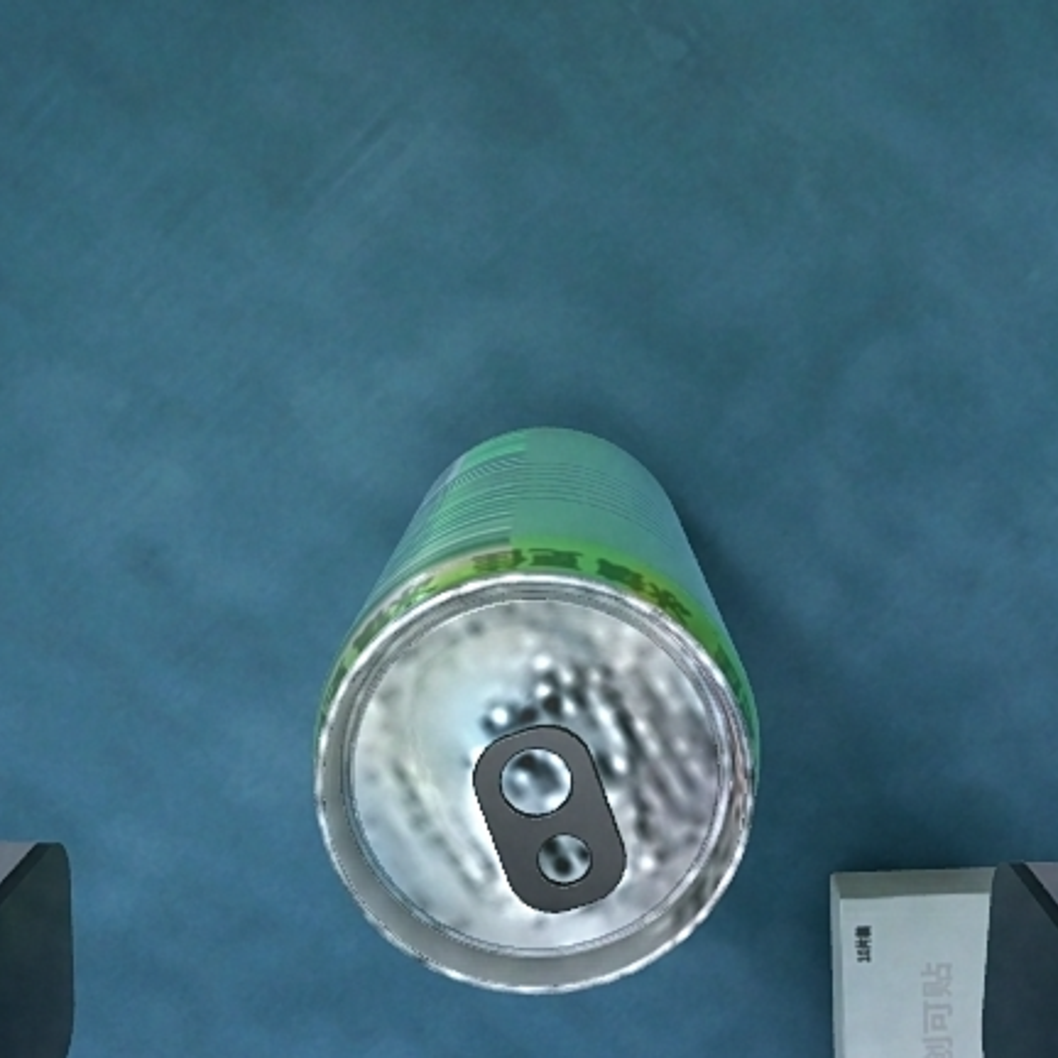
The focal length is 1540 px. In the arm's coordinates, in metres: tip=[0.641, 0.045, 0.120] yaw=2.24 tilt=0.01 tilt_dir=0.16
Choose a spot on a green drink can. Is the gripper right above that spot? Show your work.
Green drink can: pixel (593, 748)
Where the gripper would land: (537, 774)
Offset right in the image: about 0.007 m
Offset up in the image: about 0.004 m
Image right, in the arm's axes = (cos(yaw), sin(yaw)) = (cos(2.24), sin(2.24)) = (-0.620, 0.784)
Image up, in the arm's axes = (-sin(yaw), cos(yaw)) = (-0.784, -0.620)
Move = offset right * image right + offset up * image up = 0.007 * (-0.620, 0.784) + 0.004 * (-0.784, -0.620) = (-0.007, 0.003) m
Target = tip + move = (0.641, 0.045) + (-0.007, 0.003) = (0.634, 0.048) m
Length of the move = sqrt((-0.007)^2 + 0.003^2) = 0.008 m
Lined up (within 0.02 m)? 0.008 < 0.02, so yes
